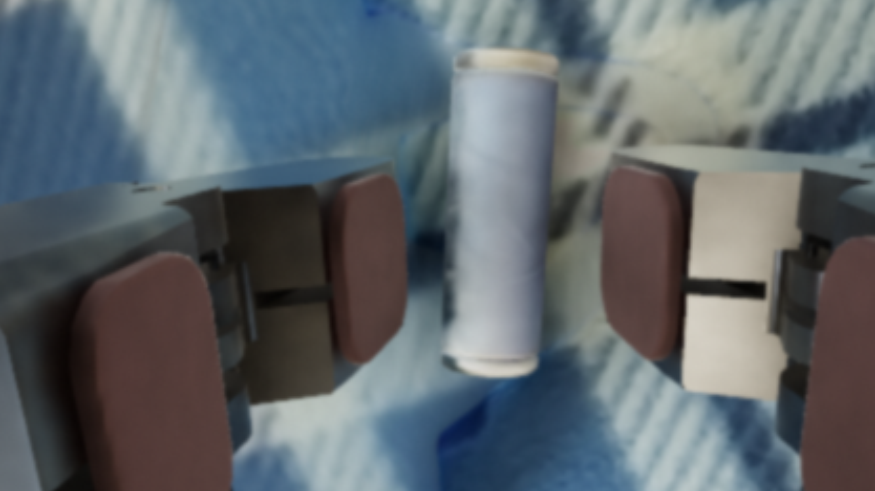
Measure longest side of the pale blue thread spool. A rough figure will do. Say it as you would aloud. Six centimetres.
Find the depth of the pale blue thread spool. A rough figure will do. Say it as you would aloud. Fourteen centimetres.
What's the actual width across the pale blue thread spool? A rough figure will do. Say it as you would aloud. Two centimetres.
